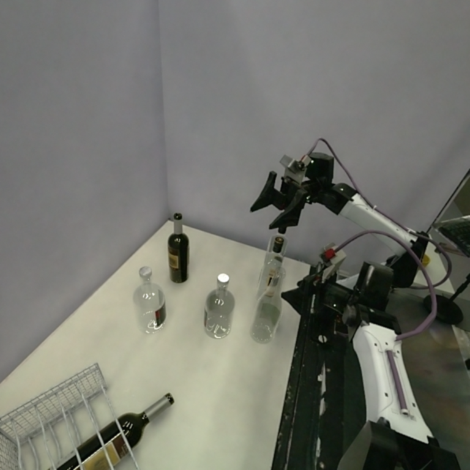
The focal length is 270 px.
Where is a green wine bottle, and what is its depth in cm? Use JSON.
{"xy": [181, 264], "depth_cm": 96.7}
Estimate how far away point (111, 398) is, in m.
0.706
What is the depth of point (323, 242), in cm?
116.0
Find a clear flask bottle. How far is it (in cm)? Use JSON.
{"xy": [215, 305], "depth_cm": 78.4}
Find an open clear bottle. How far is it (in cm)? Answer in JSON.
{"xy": [264, 327], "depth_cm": 80.9}
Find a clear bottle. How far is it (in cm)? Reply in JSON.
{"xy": [147, 298], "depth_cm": 77.2}
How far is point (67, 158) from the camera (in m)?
0.705
